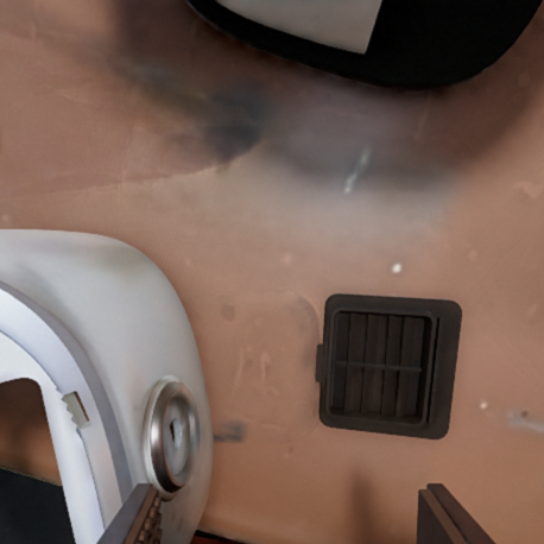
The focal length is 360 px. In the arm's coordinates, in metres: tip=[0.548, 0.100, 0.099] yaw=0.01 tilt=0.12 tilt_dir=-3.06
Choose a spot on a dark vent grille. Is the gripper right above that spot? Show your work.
Dark vent grille: pixel (375, 390)
Going straight down, the gripper lands at: (297, 383)
Gap right in the image ≈ 0.044 m
Gap up in the image ≈ 0.000 m
Image right, in the arm's axes = (cos(yaw), sin(yaw)) = (cos(0.01), sin(0.01)) = (1.000, 0.010)
Image up, in the arm's axes = (-sin(yaw), cos(yaw)) = (-0.010, 1.000)
Move = gap right × image right + gap up × image up = 0.044 × (1.000, 0.010) + 0.000 × (-0.010, 1.000) = (0.044, 0.000) m
Goal = tip + move = (0.548, 0.100) + (0.044, 0.000) = (0.592, 0.100) m
Distance to move = √(0.044² + 0.000²) = 0.044 m
Lined up (within 0.02 m)? 0.044 ≥ 0.02, so no
